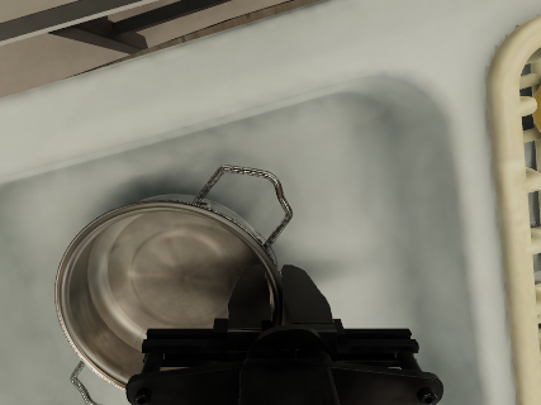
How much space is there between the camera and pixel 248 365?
0.127 metres

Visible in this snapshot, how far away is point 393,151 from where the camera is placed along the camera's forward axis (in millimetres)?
188

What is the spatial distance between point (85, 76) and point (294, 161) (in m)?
0.103

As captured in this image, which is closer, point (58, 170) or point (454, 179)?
point (454, 179)

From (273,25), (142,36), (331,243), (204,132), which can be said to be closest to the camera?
(273,25)

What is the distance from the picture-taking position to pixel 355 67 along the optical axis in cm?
13.4

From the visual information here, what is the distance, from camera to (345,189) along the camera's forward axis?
20.4 cm

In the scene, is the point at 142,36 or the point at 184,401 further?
the point at 142,36

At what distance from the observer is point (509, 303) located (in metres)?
0.159

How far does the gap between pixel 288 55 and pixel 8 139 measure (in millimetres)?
100

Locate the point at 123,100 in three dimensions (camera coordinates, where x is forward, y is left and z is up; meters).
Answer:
(0.133, 0.050, 0.034)

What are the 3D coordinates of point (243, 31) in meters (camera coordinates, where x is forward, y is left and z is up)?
(0.129, 0.009, 0.056)

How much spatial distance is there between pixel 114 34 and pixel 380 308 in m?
0.654

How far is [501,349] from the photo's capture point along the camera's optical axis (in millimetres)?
168

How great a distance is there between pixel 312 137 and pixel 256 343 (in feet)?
0.339

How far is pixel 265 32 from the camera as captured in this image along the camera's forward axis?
129 millimetres

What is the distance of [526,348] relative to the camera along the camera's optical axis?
16.0 centimetres
